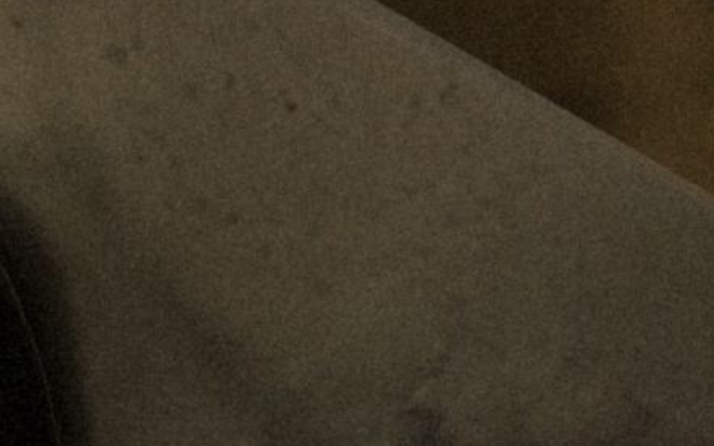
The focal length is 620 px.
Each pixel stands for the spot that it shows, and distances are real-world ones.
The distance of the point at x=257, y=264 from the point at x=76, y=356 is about 0.06 metres.
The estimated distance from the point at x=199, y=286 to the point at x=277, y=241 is 0.02 metres.
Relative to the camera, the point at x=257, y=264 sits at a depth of 0.15 metres.
